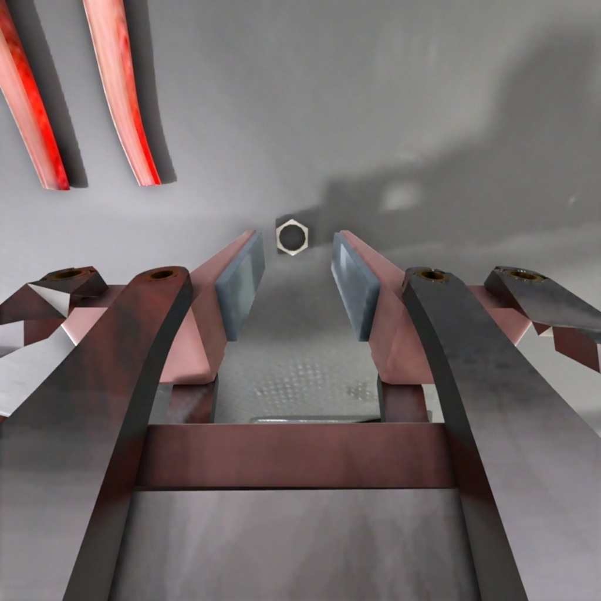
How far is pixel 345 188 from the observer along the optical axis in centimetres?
10.9

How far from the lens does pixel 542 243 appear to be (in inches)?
4.95

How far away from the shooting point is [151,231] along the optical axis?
11.9 cm

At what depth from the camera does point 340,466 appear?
0.059ft

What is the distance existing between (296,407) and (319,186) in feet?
0.626

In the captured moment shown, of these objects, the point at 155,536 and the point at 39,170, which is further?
the point at 39,170

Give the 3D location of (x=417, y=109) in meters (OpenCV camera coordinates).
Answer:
(0.053, -0.087, 0.094)

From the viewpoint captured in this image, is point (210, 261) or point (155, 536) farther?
point (210, 261)

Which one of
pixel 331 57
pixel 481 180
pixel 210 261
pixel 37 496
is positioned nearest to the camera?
pixel 37 496

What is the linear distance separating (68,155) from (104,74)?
46 millimetres

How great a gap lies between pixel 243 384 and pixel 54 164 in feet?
0.579

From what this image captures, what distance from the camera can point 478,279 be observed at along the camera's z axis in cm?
13.7

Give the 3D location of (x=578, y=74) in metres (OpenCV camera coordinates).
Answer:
(0.120, -0.098, 0.089)

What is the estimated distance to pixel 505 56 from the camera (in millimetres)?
86

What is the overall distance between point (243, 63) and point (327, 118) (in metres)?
0.040

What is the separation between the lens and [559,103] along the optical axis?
9.4cm

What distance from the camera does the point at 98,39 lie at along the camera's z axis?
74 mm
